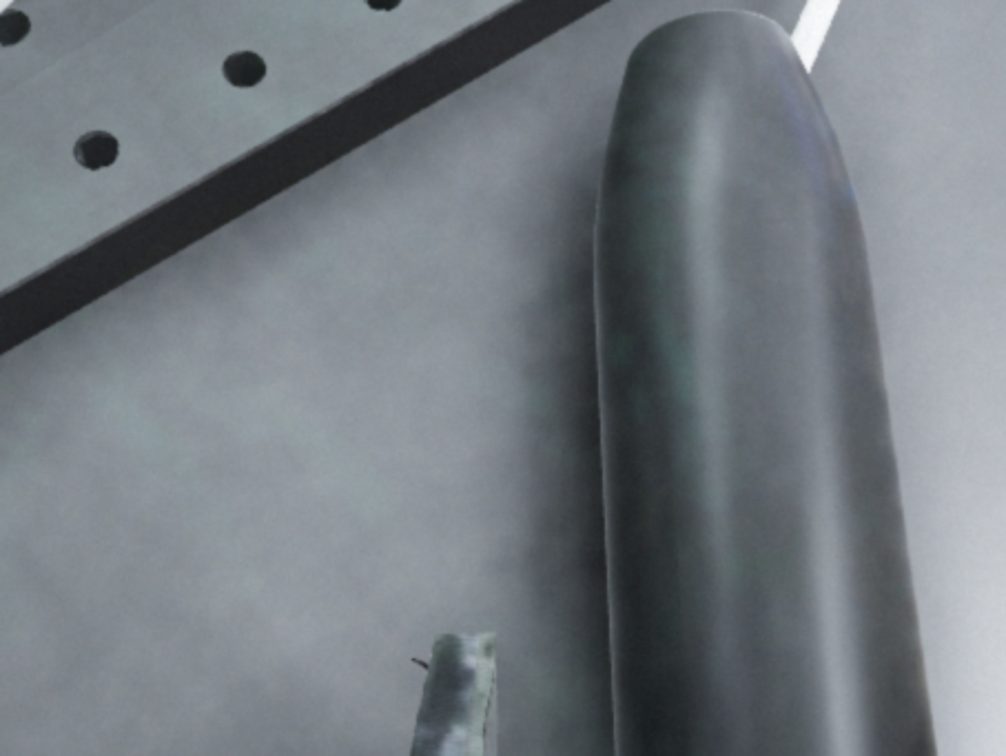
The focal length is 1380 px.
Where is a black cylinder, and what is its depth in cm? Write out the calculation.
Position in the image: (745, 617)
Edges: (607, 548), (901, 502)
Apparent size = √((901 − 607)² + (548 − 502)²) = 298 px
True size ≈ 3.7 cm
Depth = focal length × true size / apparent size = 1380 × 3.7 / 298 = 17.1 cm
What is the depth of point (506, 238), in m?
0.22
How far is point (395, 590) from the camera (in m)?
0.20
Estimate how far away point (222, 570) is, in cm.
19.6
